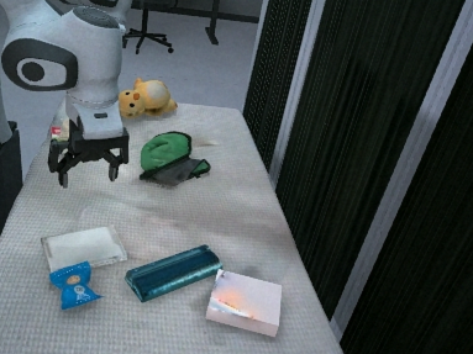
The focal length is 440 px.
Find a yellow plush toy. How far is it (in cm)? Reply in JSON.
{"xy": [146, 102], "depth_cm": 137.0}
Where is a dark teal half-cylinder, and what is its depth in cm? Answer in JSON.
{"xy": [208, 263], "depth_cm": 84.4}
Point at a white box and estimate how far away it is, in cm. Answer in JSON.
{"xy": [253, 313], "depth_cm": 74.2}
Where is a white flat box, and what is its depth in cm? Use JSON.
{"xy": [82, 244], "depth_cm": 85.5}
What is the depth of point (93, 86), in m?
0.699
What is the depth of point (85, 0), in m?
1.127
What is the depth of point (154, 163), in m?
1.143
